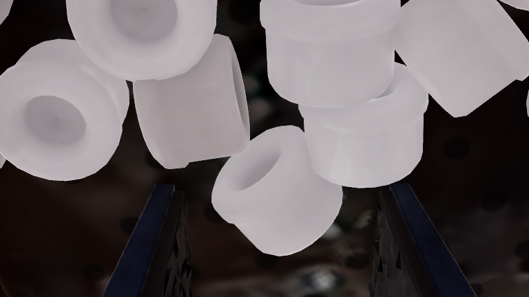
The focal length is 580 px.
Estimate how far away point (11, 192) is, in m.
0.131
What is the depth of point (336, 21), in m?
0.089
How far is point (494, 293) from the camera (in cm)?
15.1
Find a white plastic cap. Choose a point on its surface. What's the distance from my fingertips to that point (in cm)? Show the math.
Where the fingertips would meet: at (281, 243), depth ≈ 11.8 cm
White plastic cap: at (265, 194), depth ≈ 10.6 cm
Forward = object depth - fingertip depth = 10.6 - 11.8 = -1.2 cm
Right of the fingertips ≈ -0.3 cm
Down from the fingertips ≈ -1.1 cm
Total distance = √(forward² + right² + down²) = √((-1.2)² + (-0.3)² + (-1.1)²) = 1.7 cm
